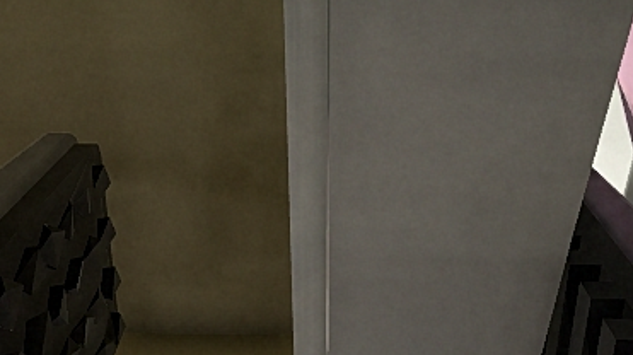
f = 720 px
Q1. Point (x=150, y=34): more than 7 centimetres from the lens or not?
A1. Yep.

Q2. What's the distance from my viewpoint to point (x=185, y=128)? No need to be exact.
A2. About 0.14 metres.

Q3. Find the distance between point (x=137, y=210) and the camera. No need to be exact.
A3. About 0.15 metres.

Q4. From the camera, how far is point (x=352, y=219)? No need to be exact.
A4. About 0.04 metres.

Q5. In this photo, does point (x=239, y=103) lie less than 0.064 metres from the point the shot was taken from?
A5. Nope.

